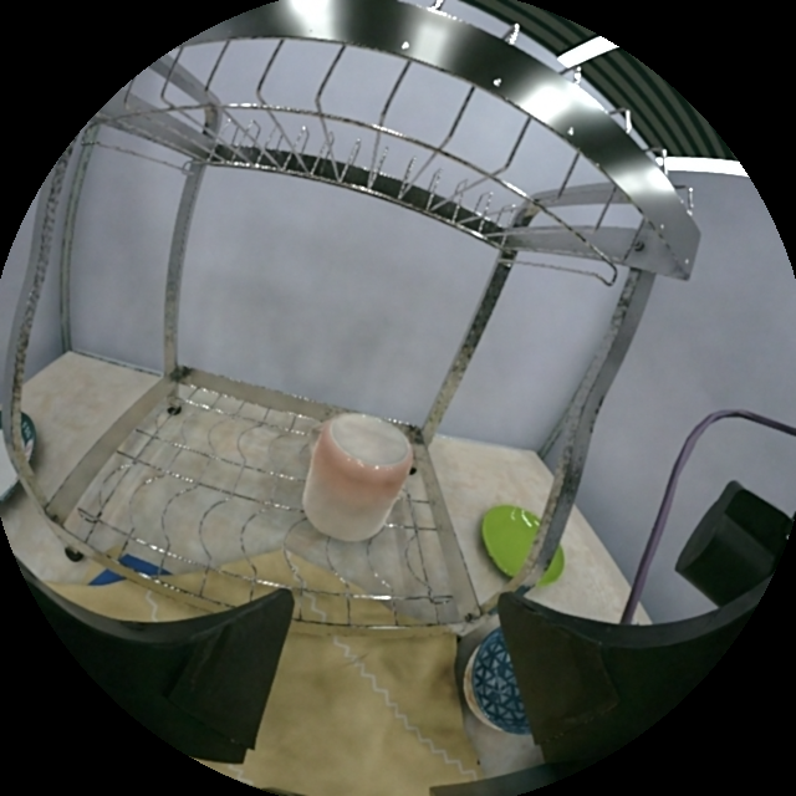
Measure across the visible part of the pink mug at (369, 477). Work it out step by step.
Physical size ≈ 8.0 cm
Opposite edges: (309, 472), (405, 481)
Size in pixels = √((405 - 309)² + (481 - 472)²) = 96 px
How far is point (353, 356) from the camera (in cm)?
49.6
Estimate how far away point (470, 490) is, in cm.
44.9
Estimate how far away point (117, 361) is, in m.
0.37
